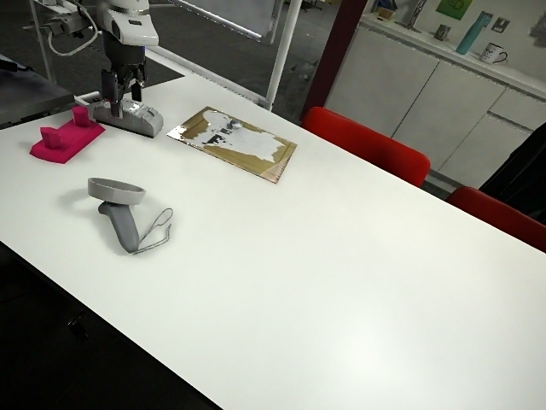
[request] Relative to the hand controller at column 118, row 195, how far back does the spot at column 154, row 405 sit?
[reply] 0.459 metres
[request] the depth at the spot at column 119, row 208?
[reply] 0.473 metres
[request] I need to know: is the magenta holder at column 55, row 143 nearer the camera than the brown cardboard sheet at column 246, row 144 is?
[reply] yes
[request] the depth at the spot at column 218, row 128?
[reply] 0.792 metres
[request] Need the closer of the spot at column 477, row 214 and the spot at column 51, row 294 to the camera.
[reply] the spot at column 477, row 214
